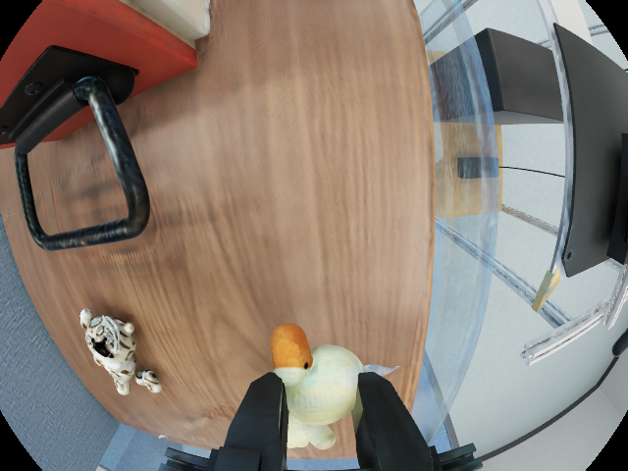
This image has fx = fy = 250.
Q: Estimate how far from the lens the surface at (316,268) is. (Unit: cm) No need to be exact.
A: 11 cm.
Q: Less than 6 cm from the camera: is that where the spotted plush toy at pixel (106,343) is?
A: Nope.
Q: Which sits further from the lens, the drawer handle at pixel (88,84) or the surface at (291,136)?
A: The surface at (291,136).
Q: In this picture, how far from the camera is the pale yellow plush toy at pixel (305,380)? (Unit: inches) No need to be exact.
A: 3 in.
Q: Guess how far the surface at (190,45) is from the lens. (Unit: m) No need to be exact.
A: 0.08 m.
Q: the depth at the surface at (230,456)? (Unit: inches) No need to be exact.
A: 2 in.
